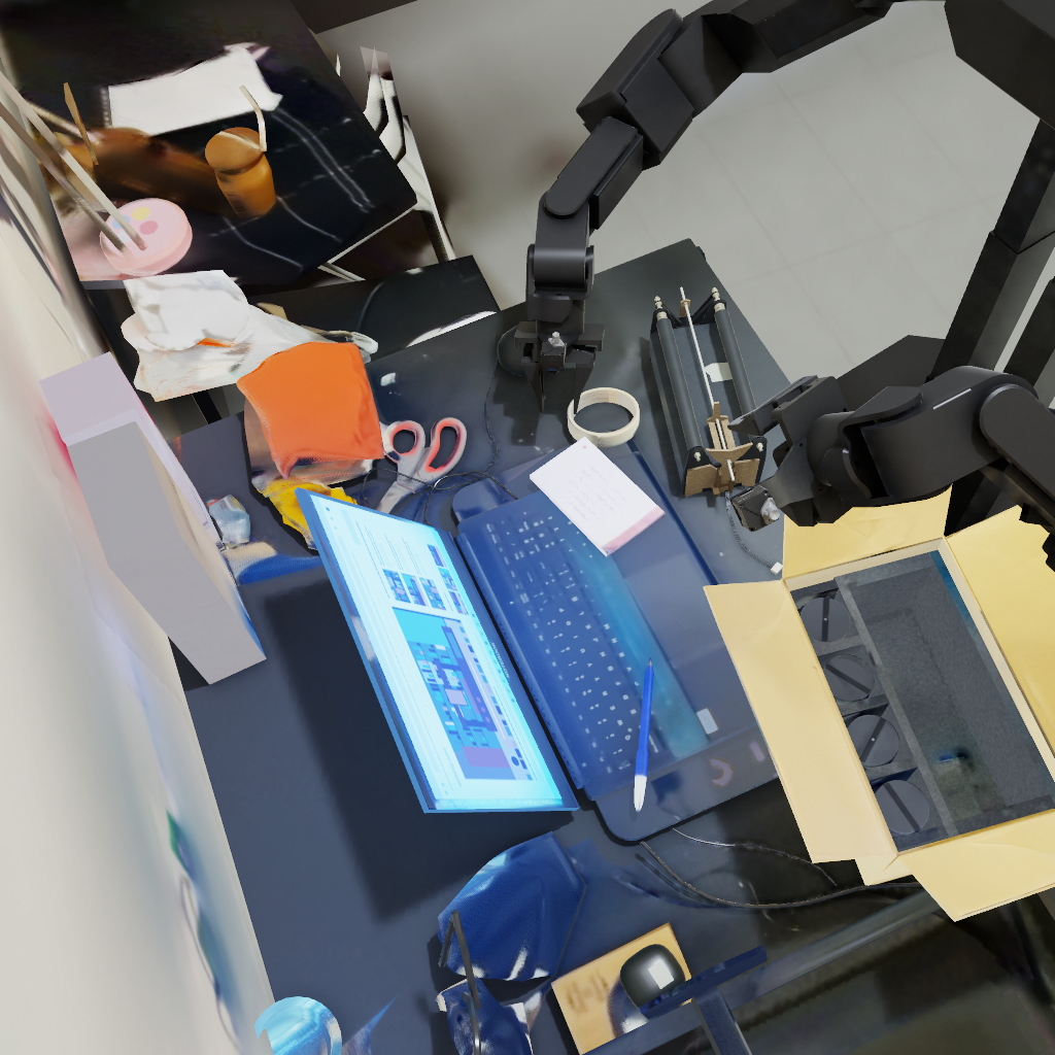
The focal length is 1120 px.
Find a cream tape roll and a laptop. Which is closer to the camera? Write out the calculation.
Cream tape roll: pixel (611, 395), depth: about 139.0 cm
Laptop: pixel (525, 565), depth: about 126.2 cm
Depths: 126.2 < 139.0
Closer to the camera: laptop
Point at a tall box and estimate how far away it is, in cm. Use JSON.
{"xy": [155, 512], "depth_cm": 102.2}
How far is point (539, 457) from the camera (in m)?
1.349
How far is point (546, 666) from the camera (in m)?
1.201
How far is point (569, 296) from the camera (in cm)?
126.3
